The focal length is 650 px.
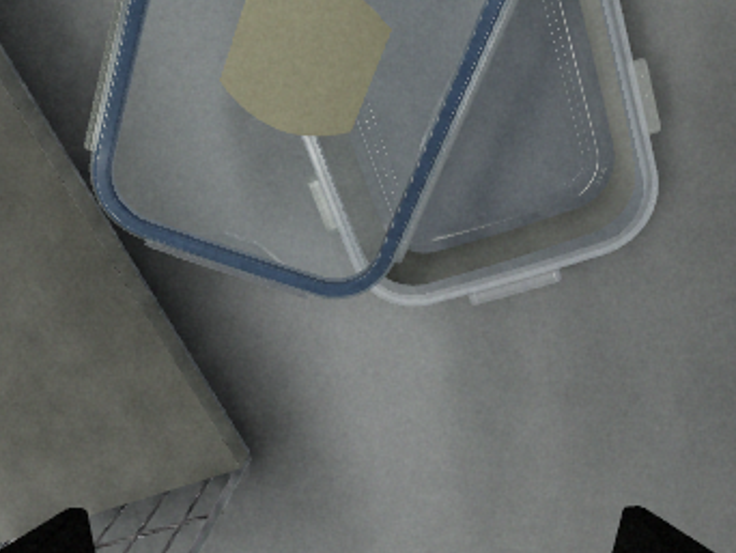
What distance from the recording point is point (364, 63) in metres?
0.17

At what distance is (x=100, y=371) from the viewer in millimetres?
266

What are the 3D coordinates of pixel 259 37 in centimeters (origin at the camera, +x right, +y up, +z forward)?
(-2.8, 6.0, 16.7)

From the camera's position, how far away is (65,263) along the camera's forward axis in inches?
9.86

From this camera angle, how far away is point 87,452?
0.929 ft

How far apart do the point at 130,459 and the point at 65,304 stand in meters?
0.07

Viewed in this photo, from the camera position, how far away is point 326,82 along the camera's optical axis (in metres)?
0.17

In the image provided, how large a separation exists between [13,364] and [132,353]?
0.186ft

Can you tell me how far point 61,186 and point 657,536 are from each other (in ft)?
0.73

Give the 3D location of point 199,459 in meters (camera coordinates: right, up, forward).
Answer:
(-0.073, -0.078, 0.274)

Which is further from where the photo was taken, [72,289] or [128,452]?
[128,452]

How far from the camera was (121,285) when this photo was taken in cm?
25.0

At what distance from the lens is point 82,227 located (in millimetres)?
244

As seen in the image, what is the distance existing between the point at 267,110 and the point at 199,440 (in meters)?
0.15

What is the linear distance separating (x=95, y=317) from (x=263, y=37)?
144mm

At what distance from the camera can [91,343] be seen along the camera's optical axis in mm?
262

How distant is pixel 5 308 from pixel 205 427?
9.5cm

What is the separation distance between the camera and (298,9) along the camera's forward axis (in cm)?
16.5

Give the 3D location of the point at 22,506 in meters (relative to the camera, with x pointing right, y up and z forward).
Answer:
(-0.165, -0.110, 0.302)
